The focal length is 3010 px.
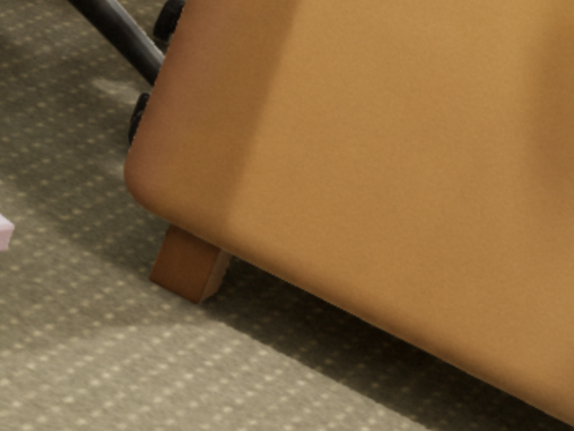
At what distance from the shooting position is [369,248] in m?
2.772

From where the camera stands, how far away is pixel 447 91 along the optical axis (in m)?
2.708

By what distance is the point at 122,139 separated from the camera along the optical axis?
322.8 cm

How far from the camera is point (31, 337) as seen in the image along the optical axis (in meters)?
2.692

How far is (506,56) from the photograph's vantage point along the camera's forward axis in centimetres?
268.0

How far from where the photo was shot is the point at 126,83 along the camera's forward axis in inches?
133.50

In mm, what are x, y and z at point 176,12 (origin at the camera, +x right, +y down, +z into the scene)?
(-129, -238, 3538)

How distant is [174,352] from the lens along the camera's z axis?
2.777 metres

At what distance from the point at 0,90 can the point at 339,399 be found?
0.619 metres

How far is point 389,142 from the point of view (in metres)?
2.740

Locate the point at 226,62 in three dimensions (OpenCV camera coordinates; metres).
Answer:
(-0.055, -0.141, 2.781)

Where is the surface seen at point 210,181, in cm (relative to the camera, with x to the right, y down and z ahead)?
(-7.1, -3.2, 281.4)

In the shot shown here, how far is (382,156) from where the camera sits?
9.007 feet
